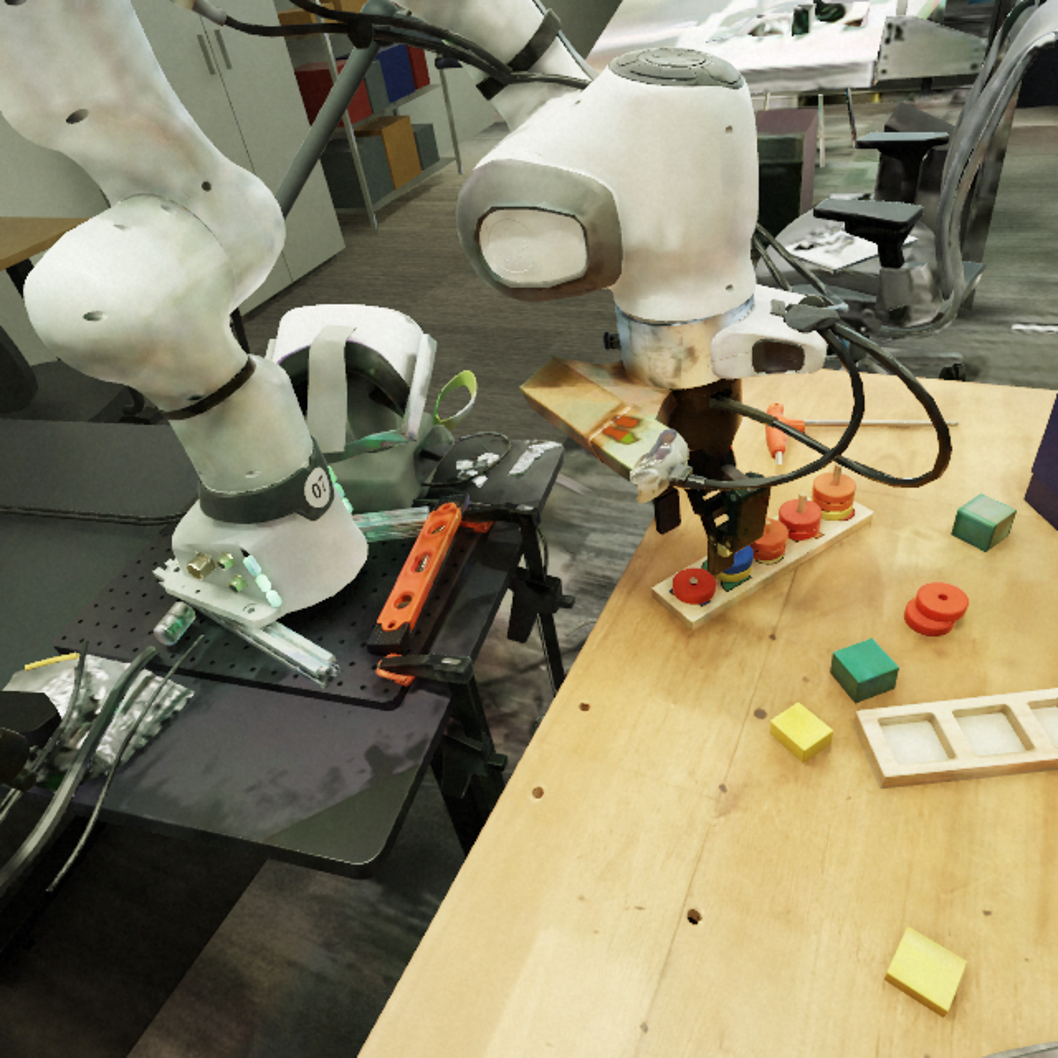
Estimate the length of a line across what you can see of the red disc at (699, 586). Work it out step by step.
Actual size ≈ 3.5 cm
Opposite edges: (673, 586), (715, 586)
Apparent size = 715 - 673 = 42 px
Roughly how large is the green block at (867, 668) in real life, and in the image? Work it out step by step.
Actual size ≈ 4.2 cm
Opposite edges: (836, 680), (892, 659)
Apparent size = √((892 - 836)² + (680 - 659)²) = 60 px
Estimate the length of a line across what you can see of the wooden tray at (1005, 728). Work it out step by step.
Actual size ≈ 5.8 cm
Opposite edges: (954, 699), (963, 780)
Apparent size = √((963 - 954)² + (780 - 699)²) = 81 px
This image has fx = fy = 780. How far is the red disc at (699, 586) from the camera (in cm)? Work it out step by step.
Distance = focal length × actual size / apparent size = 780 × 3.5 / 42 = 65.0 cm
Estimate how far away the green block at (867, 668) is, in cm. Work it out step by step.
Distance = focal length × actual size / apparent size = 780 × 4.2 / 60 = 54.6 cm
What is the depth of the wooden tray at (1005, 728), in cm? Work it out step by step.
Distance = focal length × actual size / apparent size = 780 × 5.8 / 81 = 55.9 cm
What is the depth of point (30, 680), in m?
0.814
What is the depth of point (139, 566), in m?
0.937
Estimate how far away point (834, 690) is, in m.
0.580
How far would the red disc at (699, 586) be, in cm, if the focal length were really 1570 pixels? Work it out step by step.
Distance = focal length × actual size / apparent size = 1570 × 3.5 / 42 = 130.8 cm
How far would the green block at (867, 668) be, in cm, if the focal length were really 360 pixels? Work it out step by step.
Distance = focal length × actual size / apparent size = 360 × 4.2 / 60 = 25.2 cm
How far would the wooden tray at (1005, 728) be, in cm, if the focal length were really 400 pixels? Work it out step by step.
Distance = focal length × actual size / apparent size = 400 × 5.8 / 81 = 28.6 cm
